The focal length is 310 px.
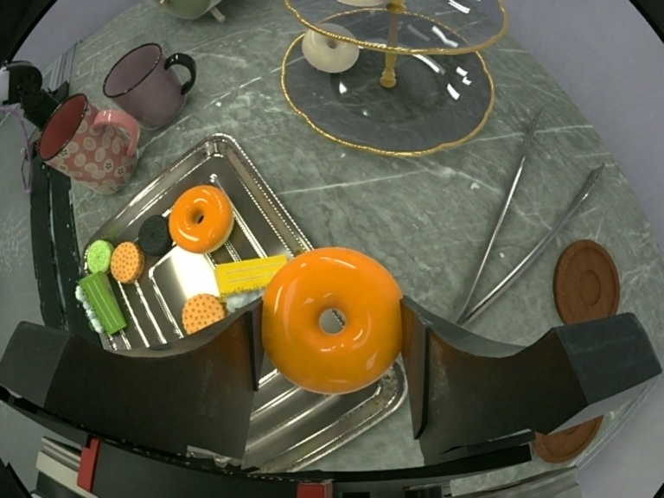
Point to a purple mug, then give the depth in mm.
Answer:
(134,91), 260 mm

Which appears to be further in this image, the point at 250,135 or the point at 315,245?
the point at 250,135

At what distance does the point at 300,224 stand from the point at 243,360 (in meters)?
0.19

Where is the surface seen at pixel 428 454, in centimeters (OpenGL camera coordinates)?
(3.5, -7.5, -9.1)

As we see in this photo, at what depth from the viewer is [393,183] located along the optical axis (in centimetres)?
29.8

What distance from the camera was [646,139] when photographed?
22.2 centimetres

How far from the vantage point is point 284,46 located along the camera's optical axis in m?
0.36

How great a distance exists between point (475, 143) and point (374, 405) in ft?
0.95

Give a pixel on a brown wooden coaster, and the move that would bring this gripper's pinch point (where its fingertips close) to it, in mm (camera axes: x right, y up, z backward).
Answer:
[572, 290], offset (256, -24, -112)

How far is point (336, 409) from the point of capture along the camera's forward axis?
0.25 meters

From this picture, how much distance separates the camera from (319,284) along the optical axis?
133 mm

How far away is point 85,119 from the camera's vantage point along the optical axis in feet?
0.73

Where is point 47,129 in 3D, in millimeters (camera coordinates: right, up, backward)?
(-337, 142, -232)

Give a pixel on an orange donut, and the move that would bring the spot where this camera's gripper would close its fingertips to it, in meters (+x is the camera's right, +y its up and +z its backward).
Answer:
[340, 373], offset (0.004, -0.034, 0.015)

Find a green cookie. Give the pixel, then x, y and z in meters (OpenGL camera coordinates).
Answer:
[98,254], at (-0.274, -0.007, -0.287)

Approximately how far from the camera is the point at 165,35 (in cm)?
39.4

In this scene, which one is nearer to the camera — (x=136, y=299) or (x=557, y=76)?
(x=136, y=299)

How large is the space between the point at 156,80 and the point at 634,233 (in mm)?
622

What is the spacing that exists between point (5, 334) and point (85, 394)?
1.946ft

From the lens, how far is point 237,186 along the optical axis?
0.31 metres

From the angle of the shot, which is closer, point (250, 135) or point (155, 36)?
point (250, 135)
